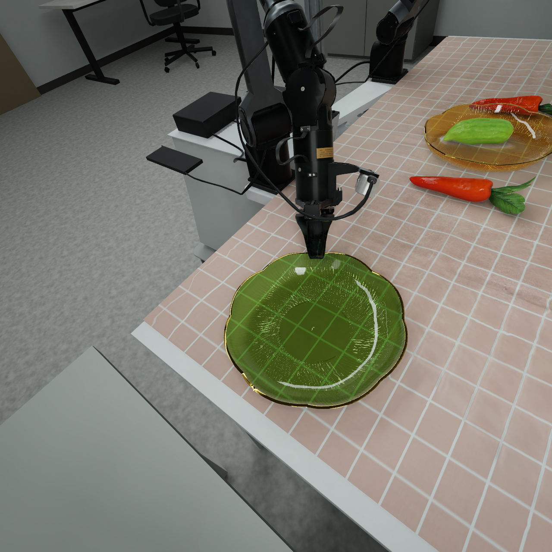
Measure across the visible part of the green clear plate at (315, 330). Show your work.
True size: about 24.9 cm
Edges: (224, 330), (407, 330)
Size in pixels = 407 - 224 = 183 px
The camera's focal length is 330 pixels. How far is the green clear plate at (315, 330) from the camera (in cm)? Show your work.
Distance from the camera = focal length * true size / size in pixels = 330 * 24.9 / 183 = 44.9 cm
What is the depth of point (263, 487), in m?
1.010
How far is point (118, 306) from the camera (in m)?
1.572
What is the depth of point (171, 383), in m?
1.277
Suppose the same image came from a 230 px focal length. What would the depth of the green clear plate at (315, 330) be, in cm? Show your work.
Distance from the camera = focal length * true size / size in pixels = 230 * 24.9 / 183 = 31.3 cm
